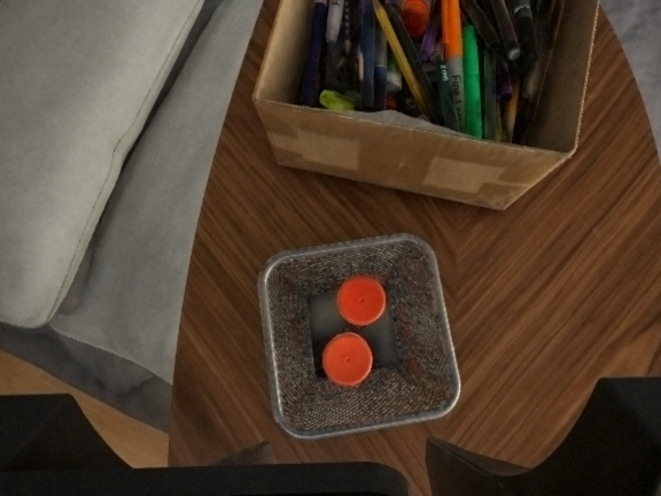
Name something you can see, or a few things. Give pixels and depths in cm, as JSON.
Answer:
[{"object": "grey mesh pen holder", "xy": [388, 356], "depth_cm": 32.4}, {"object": "yellow pencil", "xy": [413, 86], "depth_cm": 31.7}, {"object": "orange marker", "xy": [451, 39], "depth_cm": 31.3}]

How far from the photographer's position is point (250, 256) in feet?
1.138

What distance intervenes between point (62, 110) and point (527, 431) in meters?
0.704

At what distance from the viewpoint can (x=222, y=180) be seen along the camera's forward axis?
0.361m

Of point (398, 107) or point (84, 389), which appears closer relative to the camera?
point (398, 107)

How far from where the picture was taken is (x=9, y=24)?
677 mm

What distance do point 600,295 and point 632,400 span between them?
0.336 metres

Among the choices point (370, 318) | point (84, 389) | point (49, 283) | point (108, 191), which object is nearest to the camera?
point (370, 318)

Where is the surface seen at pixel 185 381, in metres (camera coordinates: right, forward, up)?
(-0.113, 0.331, -0.104)

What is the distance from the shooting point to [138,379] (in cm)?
81.5

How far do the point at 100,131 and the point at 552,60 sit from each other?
608 mm

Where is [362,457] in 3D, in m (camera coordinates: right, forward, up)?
(0.024, 0.313, -0.158)

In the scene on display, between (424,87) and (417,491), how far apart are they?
0.304 meters

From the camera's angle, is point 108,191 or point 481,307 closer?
point 481,307

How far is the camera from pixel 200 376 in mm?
331

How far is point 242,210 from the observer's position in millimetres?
355

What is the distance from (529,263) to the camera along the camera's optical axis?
33.4 centimetres

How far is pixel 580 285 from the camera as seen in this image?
328 mm
